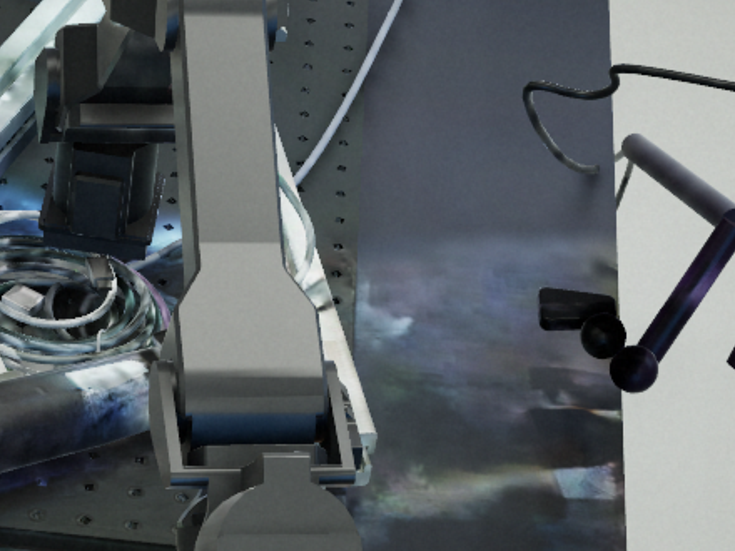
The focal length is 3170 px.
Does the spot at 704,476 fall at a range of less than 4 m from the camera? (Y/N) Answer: Y
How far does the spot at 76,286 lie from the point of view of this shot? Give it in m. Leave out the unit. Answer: 1.83
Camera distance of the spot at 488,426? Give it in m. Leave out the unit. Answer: 1.80
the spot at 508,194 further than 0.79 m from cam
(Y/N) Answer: Y
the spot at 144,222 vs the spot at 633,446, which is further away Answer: spot at 633,446
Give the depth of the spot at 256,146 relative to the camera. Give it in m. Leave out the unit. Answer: 1.36
